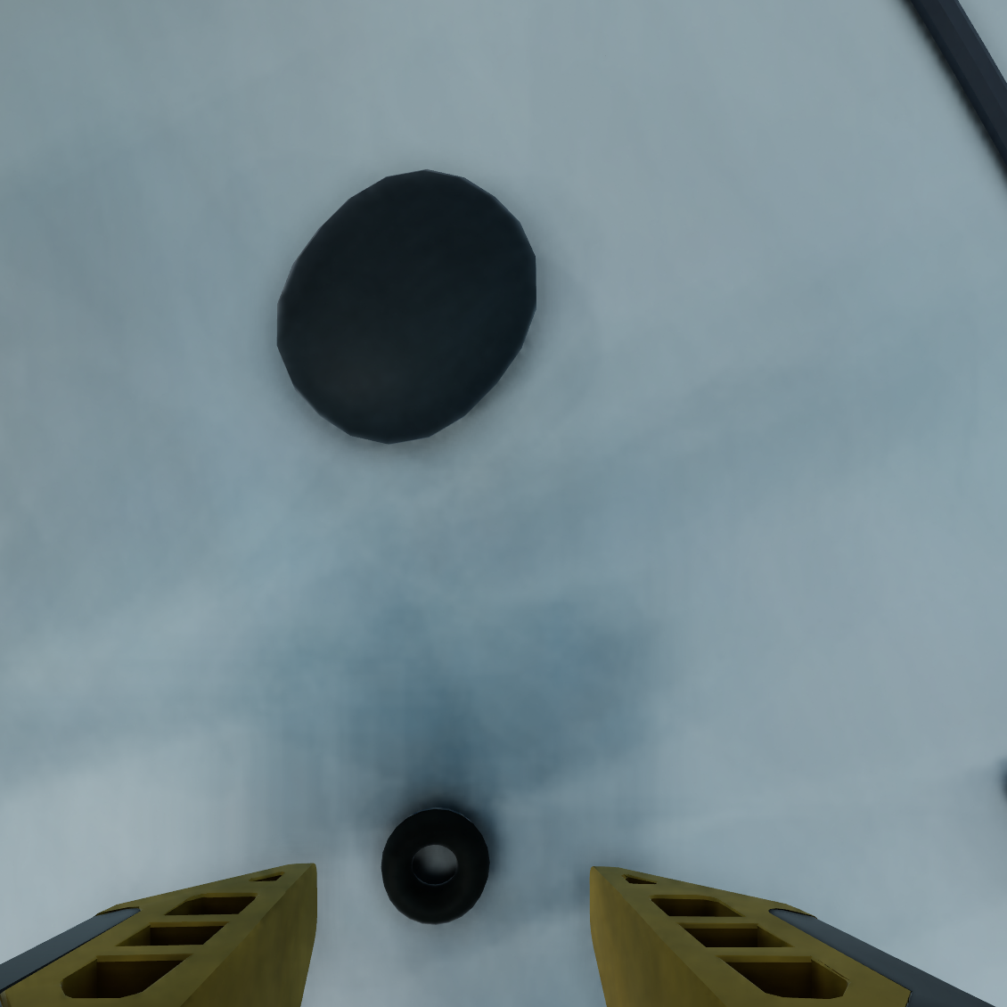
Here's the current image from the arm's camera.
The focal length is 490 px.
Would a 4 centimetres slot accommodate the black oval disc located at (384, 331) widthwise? nope
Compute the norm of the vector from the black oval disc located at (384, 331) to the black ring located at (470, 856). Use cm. 11 centimetres
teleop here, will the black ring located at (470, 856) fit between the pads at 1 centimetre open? nope
